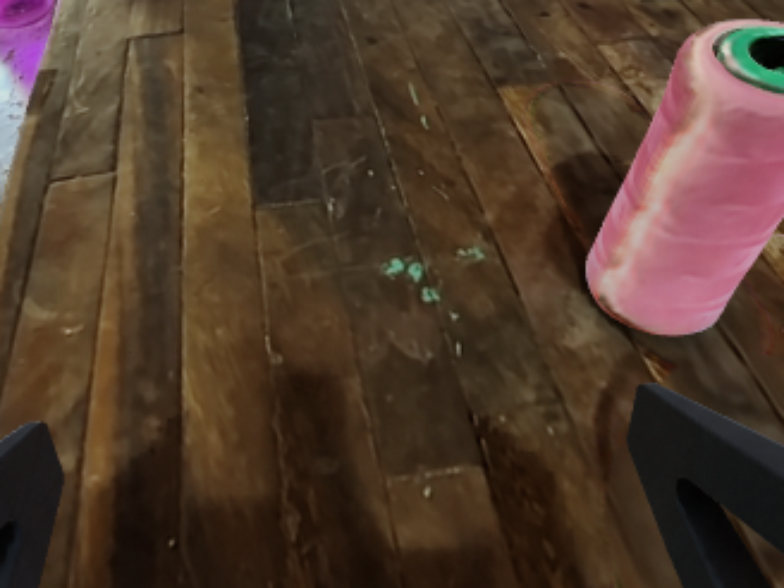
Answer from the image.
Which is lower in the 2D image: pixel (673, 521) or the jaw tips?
Pixel (673, 521)
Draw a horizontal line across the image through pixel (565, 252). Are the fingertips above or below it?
Below
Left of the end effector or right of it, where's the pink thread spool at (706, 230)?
Right
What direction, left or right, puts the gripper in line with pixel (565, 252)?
Right
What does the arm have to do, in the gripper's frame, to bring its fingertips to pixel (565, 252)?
Right 4.2 inches, down 2.1 inches, forward 6.1 inches
